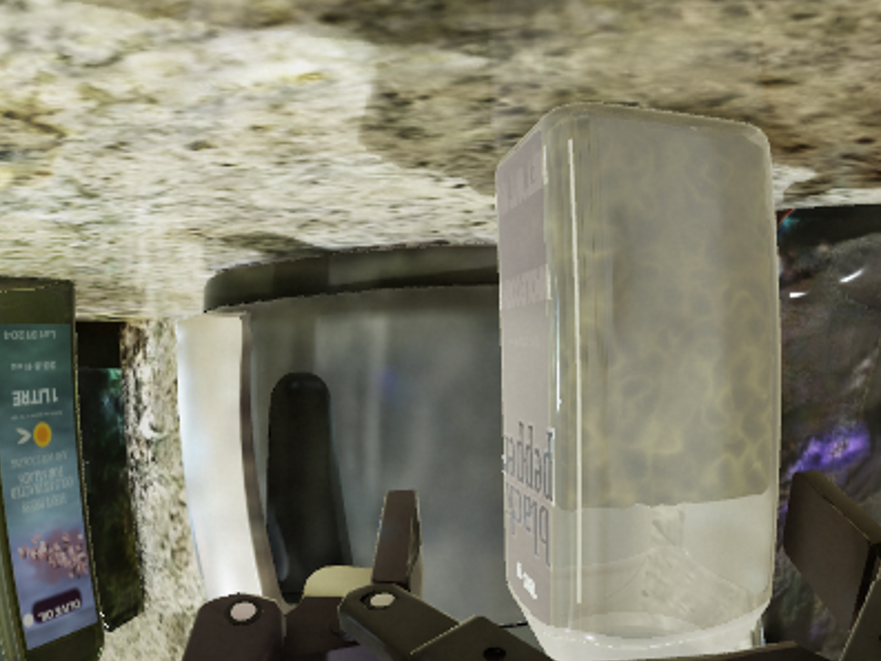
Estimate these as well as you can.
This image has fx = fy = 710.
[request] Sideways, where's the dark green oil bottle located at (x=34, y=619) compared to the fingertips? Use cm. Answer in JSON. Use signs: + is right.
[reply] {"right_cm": -25.8}
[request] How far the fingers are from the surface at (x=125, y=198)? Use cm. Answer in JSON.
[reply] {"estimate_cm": 15.9}
